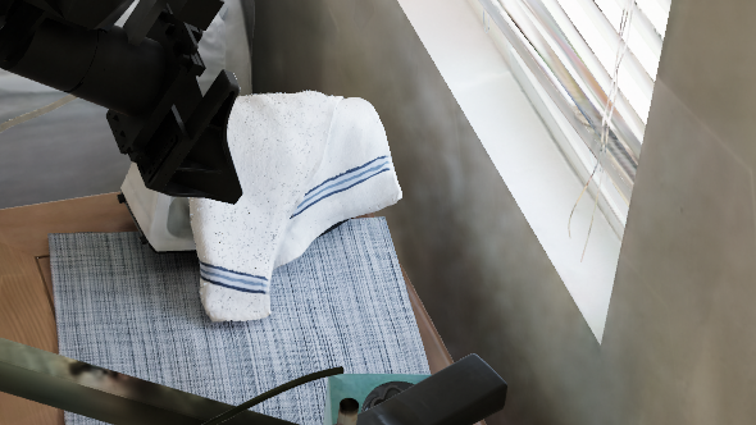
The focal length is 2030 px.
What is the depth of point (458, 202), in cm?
202.6
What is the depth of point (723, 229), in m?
1.481
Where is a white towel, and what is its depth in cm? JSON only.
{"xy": [337, 170], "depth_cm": 194.2}
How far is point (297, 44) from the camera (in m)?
2.498
